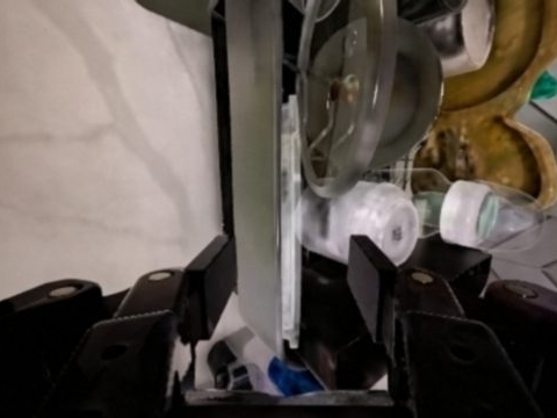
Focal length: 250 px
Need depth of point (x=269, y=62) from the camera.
I'd say 15.0 cm.
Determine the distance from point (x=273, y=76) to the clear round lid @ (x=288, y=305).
That's roughly 12.6 cm.
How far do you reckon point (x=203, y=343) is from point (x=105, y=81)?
Straight line: 26.7 cm.
